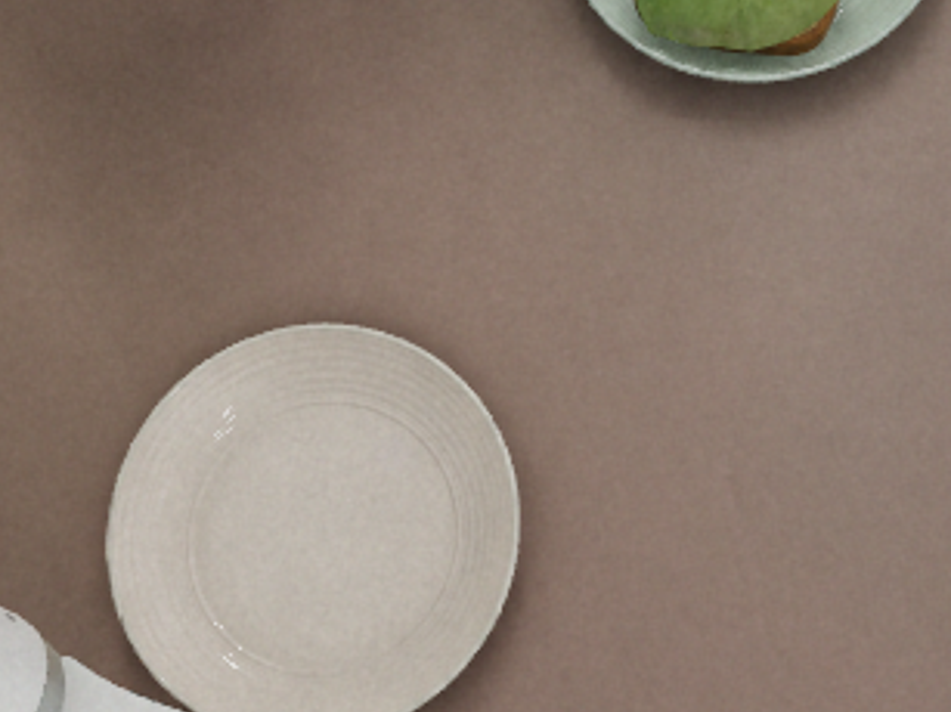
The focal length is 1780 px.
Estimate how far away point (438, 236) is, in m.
0.910
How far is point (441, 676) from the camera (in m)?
0.820
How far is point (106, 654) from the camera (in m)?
0.867
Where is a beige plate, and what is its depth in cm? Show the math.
Location: (394, 534)
Edges: (106, 534), (520, 534)
Apparent size = 520 - 106 = 414 px
Actual size ~ 20.0 cm
Distance from the camera = focal length * actual size / apparent size = 1780 * 20.0 / 414 = 86.0 cm
